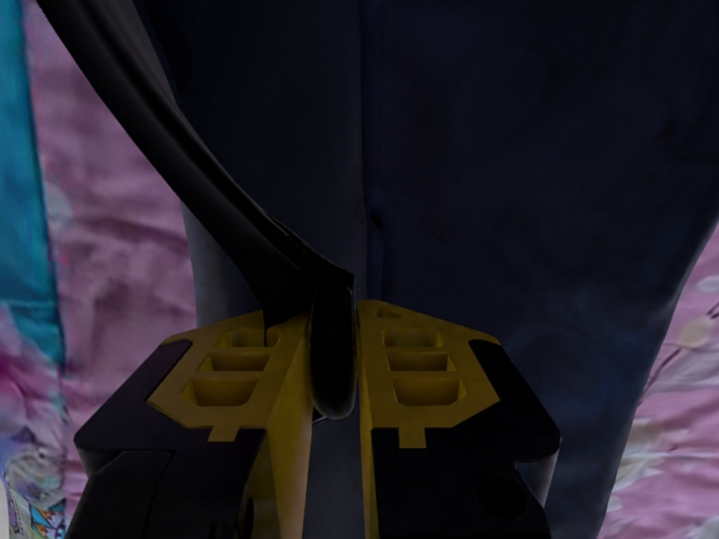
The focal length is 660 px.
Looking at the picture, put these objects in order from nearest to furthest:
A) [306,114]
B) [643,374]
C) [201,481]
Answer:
[201,481] < [306,114] < [643,374]

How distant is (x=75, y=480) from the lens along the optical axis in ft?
1.387

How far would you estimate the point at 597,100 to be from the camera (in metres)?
0.304

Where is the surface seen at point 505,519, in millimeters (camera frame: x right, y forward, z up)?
(17, 77, -29)

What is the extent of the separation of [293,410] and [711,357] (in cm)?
45.9

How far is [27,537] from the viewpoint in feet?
1.638

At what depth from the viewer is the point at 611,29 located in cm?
28.4

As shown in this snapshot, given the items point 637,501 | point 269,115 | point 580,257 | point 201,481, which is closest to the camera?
point 201,481

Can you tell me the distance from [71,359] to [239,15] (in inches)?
9.32

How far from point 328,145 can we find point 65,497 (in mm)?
315

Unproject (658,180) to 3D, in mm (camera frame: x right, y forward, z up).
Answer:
(153, 334, 46)

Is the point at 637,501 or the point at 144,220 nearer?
the point at 144,220

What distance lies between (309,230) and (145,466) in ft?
0.663

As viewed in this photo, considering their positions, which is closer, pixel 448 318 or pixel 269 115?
pixel 269 115

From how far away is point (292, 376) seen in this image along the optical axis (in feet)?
0.370

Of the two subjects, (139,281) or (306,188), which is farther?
(139,281)

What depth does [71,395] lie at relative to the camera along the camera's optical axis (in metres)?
0.378

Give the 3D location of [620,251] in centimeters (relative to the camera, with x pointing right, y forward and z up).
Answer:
(14.5, 36.4, 1.0)

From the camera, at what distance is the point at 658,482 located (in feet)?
1.878

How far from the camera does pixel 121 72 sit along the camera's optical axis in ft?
0.353

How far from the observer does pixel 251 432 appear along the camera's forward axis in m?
0.087

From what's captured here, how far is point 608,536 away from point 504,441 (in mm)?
611

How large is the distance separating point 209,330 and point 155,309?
227 millimetres
